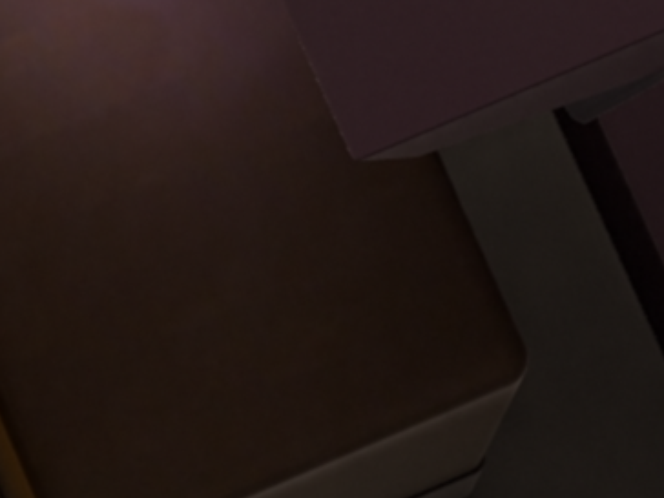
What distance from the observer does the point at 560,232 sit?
218.5 centimetres

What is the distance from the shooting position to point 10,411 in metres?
1.87

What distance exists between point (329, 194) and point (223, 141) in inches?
1.50

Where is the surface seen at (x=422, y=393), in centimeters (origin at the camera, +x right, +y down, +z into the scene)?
(2.9, 4.6, 187.6)

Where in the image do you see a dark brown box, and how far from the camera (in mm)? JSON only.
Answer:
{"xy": [55, 261], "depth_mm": 1878}

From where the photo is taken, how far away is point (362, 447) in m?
1.88

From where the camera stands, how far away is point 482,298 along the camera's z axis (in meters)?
1.88

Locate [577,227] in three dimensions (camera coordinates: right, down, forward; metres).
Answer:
(0.091, -0.008, 2.186)

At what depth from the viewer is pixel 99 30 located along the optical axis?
6.208ft

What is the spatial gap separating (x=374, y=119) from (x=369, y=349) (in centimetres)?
16.3

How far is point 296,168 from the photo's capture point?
6.190ft

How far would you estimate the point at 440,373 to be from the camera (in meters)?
1.88

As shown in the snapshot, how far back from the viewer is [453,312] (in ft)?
6.17
